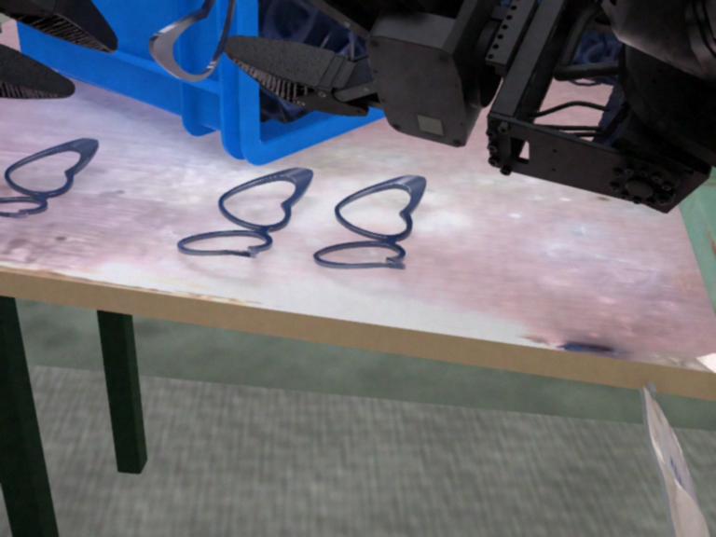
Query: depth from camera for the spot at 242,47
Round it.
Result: approximately 0.49 metres
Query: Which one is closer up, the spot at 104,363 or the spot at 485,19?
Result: the spot at 485,19
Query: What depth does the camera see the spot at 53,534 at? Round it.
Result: approximately 1.03 metres
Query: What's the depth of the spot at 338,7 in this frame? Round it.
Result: approximately 0.40 metres
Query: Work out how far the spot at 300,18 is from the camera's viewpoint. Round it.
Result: approximately 0.64 metres
